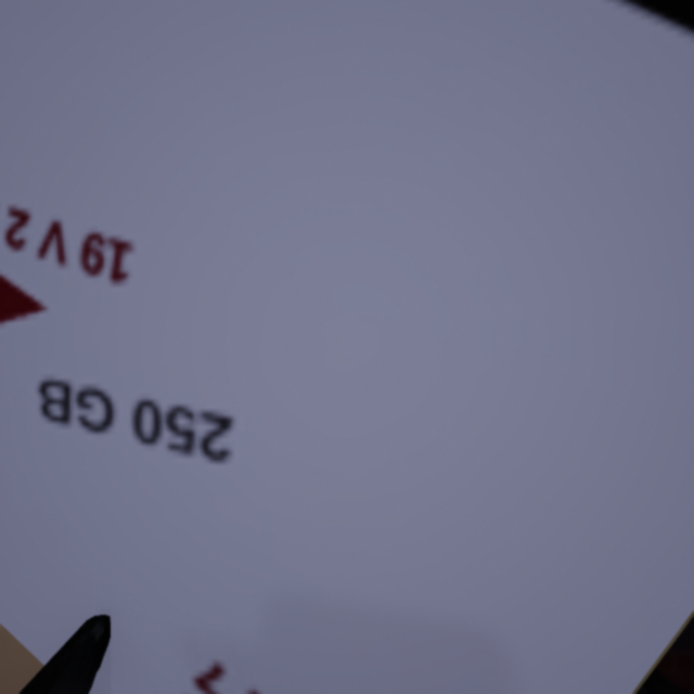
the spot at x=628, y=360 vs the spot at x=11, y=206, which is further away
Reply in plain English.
In terms of distance to the camera, between the spot at x=628, y=360 and the spot at x=11, y=206 the larger belongs to the spot at x=11, y=206.
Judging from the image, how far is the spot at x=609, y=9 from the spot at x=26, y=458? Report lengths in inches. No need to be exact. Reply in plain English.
distance from the spot at x=609, y=9 to the spot at x=26, y=458 is roughly 5 inches
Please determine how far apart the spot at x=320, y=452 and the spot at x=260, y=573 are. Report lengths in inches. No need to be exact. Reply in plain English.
Measured in 3D, the distance from the spot at x=320, y=452 to the spot at x=260, y=573 is 1 inch.
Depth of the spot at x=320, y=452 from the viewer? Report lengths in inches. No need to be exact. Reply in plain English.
Looking through the camera, the spot at x=320, y=452 is about 3 inches away.
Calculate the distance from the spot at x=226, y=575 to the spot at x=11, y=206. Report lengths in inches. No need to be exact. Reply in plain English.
The segment joining the spot at x=226, y=575 and the spot at x=11, y=206 has a length of 4 inches.
